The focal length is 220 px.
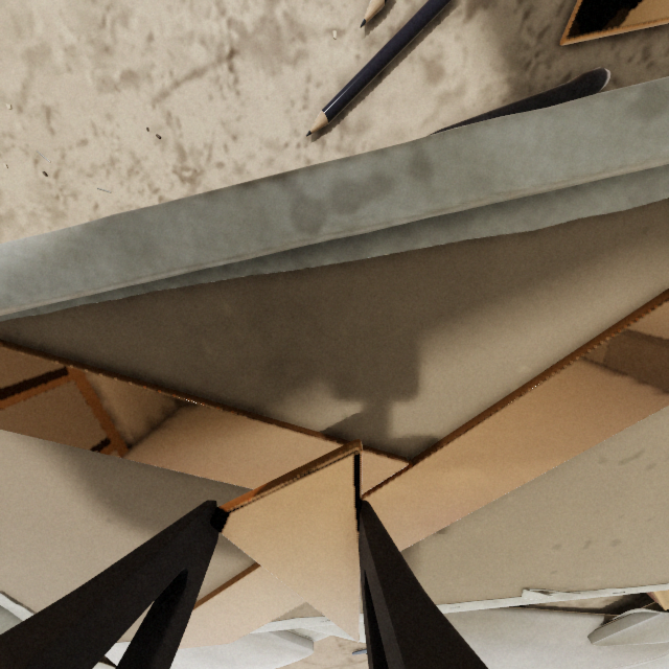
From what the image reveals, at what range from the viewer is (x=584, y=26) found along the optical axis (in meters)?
0.118

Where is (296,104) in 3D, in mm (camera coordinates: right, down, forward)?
(-23, -142, 133)

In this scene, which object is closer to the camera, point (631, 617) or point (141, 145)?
point (141, 145)

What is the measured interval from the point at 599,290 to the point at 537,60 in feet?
0.466

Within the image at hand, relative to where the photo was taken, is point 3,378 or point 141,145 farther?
point 141,145

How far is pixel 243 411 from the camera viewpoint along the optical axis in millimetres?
122

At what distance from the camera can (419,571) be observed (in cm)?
17.9

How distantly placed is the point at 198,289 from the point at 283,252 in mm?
45

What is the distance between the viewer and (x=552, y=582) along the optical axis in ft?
0.609

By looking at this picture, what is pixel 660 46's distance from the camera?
124 mm

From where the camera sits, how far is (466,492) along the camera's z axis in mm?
139

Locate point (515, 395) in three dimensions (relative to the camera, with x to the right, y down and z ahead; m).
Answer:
(0.097, 0.033, 0.116)

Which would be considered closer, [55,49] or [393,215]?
[393,215]

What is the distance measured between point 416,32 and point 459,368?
185 millimetres

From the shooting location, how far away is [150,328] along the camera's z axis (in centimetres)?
10.7

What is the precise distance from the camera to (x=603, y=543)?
16.7cm

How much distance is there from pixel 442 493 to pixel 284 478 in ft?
0.427

